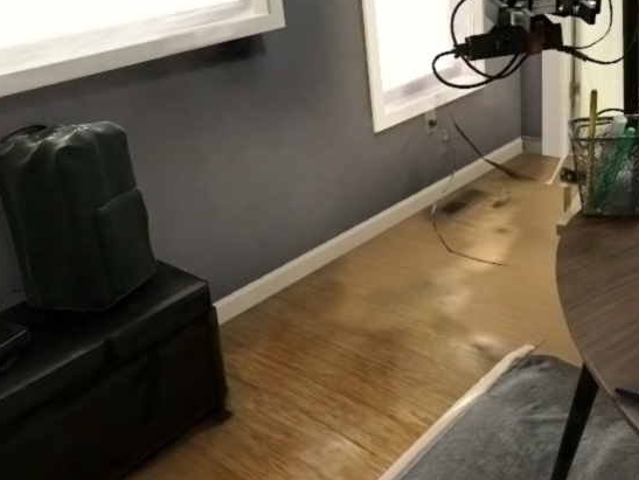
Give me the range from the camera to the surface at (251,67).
2.47m.
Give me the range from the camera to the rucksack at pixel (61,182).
1.72m.
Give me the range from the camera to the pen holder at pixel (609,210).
0.87m.
